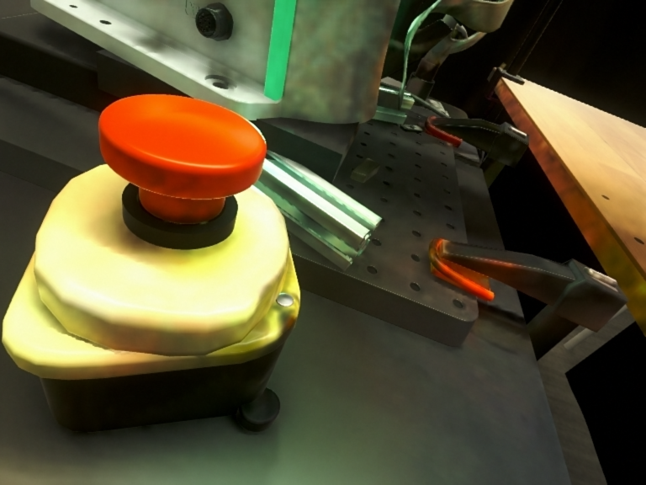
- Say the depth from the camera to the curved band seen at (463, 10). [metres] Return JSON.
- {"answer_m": 0.335}
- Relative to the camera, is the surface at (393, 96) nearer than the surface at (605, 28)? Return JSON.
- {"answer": true}
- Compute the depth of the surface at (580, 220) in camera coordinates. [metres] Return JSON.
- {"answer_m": 0.398}
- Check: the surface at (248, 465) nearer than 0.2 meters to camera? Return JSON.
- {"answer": true}
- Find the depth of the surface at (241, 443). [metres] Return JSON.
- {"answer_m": 0.137}
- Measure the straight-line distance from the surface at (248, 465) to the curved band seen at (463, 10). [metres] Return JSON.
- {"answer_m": 0.379}
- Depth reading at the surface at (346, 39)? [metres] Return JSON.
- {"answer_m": 0.206}
